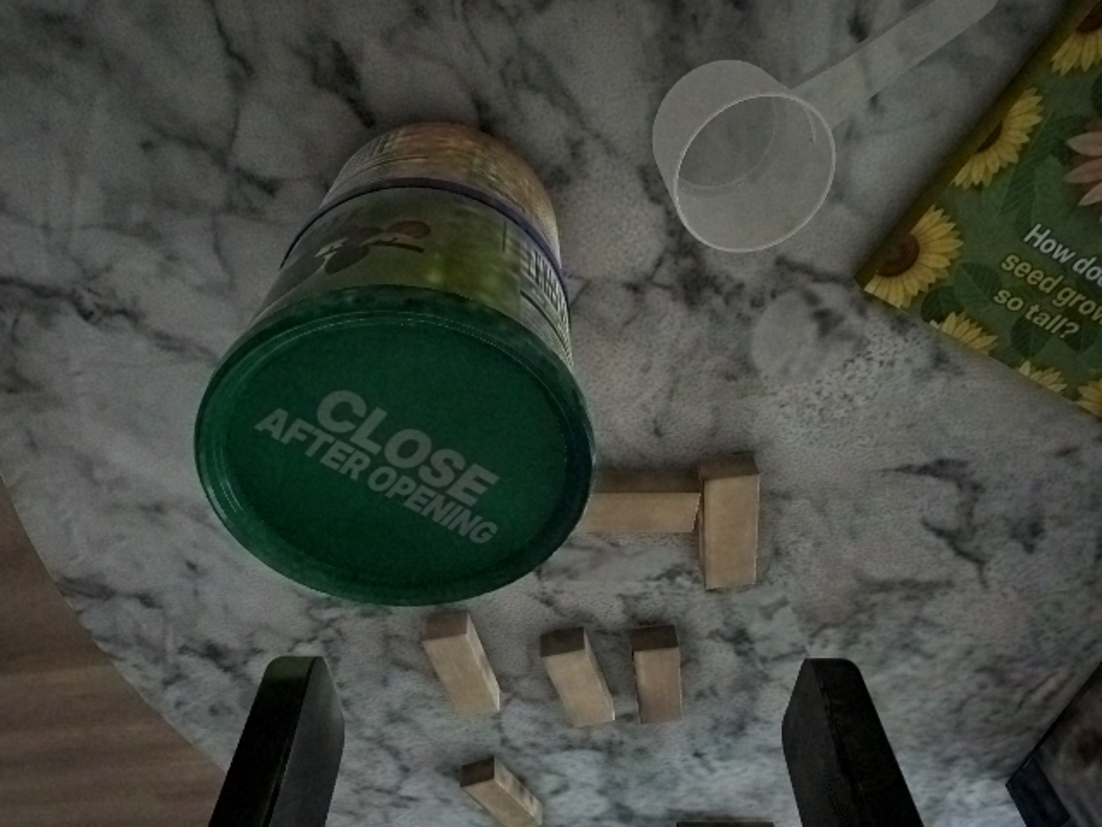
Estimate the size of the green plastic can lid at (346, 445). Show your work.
True span ≈ 8.5 cm
Endpoints: (192, 445), (595, 445)
Span in the image = 595 - 192 = 403 px
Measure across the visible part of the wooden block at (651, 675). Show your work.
True span ≈ 2.5 cm
Endpoints: (635, 677), (679, 672)
Span in the image = sqrt((679 - 635)^2 + (677 - 672)^2) = 44 px
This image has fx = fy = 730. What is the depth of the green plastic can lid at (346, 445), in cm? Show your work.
Depth = focal length * true span / span in the image = 730 * 8.5 / 403 = 15.4 cm
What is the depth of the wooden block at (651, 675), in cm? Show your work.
Depth = focal length * true span / span in the image = 730 * 2.5 / 44 = 41.5 cm
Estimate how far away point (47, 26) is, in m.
0.223
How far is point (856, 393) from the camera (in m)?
0.317
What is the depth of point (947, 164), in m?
0.254
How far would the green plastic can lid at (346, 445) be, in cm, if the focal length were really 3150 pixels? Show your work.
Depth = focal length * true span / span in the image = 3150 * 8.5 / 403 = 66.4 cm
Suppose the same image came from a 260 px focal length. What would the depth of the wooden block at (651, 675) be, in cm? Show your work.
Depth = focal length * true span / span in the image = 260 * 2.5 / 44 = 14.8 cm
